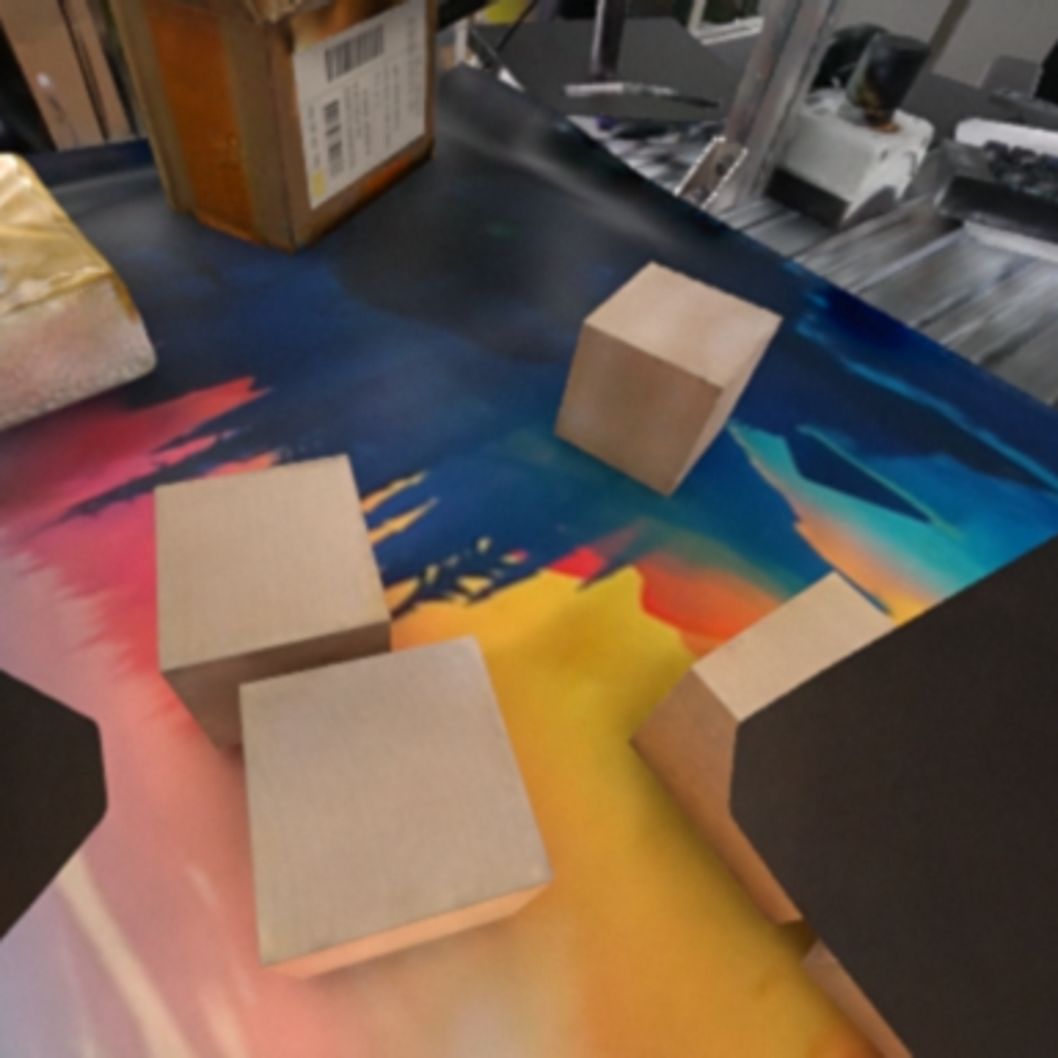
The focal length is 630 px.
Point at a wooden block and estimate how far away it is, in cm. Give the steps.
Position in the image: (359, 863)
Endpoints: (350, 661), (412, 944)
Size in pixels = √((412 - 350)² + (944 - 661)²) = 290 px
Real size ≈ 6.4 cm
Distance = focal length · real size / size in pixels = 630 · 6.4 / 290 = 13.9 cm
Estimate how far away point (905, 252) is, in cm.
40.8
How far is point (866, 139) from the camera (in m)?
0.385
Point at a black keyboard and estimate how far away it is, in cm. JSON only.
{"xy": [1001, 185], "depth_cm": 40.6}
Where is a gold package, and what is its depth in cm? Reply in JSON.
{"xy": [23, 345], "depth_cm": 25.4}
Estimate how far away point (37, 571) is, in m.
0.234
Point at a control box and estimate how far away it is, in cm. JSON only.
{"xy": [874, 152], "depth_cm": 38.3}
